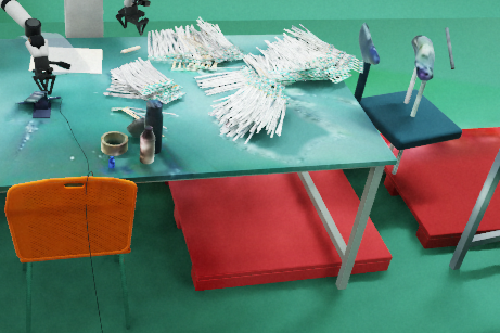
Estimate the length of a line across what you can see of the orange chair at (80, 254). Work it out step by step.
Real span ≈ 40.5 cm
Edges: (20, 262), (130, 249)
Span in pixels = √((130 - 20)² + (262 - 249)²) = 111 px
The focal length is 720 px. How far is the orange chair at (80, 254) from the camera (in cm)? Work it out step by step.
Distance = focal length × real span / span in pixels = 720 × 40.5 / 111 = 262.7 cm
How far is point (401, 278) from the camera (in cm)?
348.3
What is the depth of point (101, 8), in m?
3.281
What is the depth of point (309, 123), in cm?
298.5
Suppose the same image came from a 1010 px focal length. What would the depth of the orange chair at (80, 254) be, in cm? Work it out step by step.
Distance = focal length × real span / span in pixels = 1010 × 40.5 / 111 = 368.5 cm
